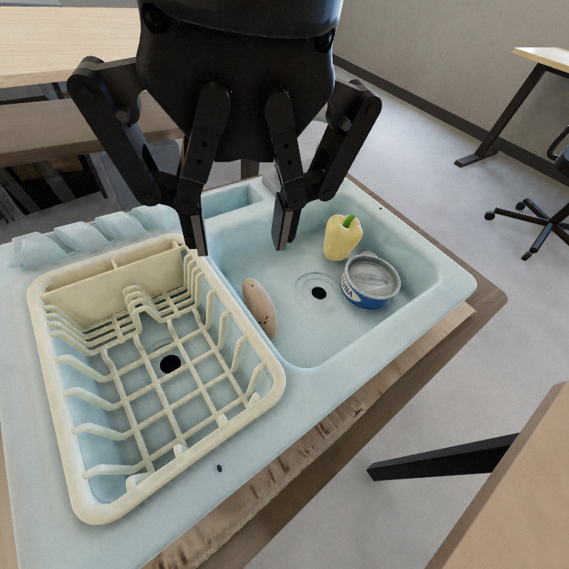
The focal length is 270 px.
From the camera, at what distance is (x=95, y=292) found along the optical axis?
225mm

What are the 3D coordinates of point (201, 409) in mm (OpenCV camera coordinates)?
(-68, 103, 223)

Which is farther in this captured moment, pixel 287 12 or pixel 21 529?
pixel 21 529

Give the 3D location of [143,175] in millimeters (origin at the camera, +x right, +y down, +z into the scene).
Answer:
(-70, -54, 133)

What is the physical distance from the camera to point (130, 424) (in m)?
0.205

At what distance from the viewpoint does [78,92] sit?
4.03 inches

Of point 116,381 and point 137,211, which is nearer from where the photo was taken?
point 116,381

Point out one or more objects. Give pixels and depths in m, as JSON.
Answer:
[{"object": "yellow bell pepper", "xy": [341, 226], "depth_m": 0.314}, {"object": "low can", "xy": [360, 301], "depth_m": 0.303}, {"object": "yellow dish rack", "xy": [150, 277], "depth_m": 0.248}]

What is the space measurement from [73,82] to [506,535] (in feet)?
1.396

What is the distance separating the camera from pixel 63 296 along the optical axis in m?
0.211

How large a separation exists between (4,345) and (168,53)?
0.692 feet

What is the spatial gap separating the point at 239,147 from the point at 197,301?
6.25 inches

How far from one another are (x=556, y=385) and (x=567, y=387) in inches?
0.59

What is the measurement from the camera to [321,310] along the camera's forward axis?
304mm

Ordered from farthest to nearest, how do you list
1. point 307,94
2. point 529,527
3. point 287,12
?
point 529,527
point 307,94
point 287,12

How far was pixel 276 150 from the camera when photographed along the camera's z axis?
0.437ft

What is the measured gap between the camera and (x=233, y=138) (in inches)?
5.13

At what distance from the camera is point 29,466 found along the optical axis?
0.147m
